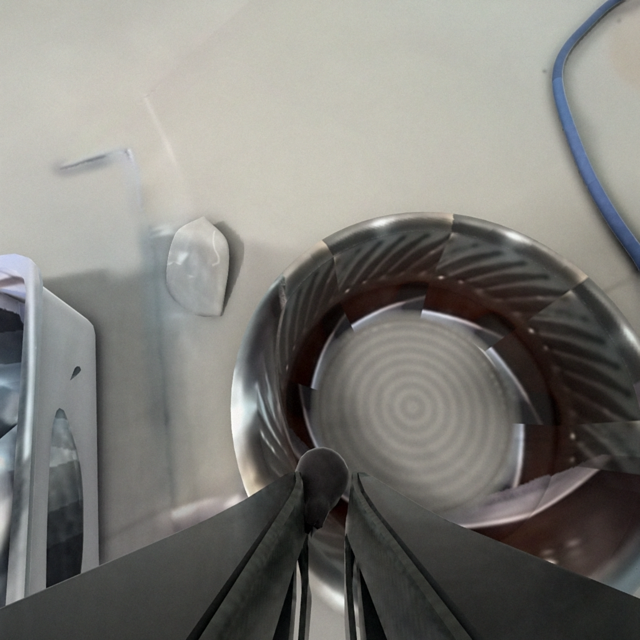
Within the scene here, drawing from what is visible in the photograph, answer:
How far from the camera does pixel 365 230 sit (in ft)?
0.563

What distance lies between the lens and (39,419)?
0.498 feet

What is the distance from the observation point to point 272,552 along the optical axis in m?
0.033

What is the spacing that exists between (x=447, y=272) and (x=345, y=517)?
0.136m

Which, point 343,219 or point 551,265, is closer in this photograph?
point 551,265

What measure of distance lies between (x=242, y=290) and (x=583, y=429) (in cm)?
19.6

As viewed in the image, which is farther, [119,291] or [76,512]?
[119,291]

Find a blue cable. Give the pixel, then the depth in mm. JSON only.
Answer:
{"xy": [614, 222], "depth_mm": 236}

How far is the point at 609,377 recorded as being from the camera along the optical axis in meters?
0.154

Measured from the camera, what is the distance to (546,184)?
0.256 metres

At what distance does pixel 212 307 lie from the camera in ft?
0.724

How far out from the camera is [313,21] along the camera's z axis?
12.97 inches

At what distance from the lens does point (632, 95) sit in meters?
0.288

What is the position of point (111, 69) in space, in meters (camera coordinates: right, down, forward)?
(-0.182, -0.219, 0.309)

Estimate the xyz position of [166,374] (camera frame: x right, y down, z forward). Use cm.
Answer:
(-9.1, 3.2, 20.9)

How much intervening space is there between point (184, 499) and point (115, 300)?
0.129 meters

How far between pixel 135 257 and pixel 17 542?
167mm

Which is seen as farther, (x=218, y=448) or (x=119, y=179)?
(x=119, y=179)
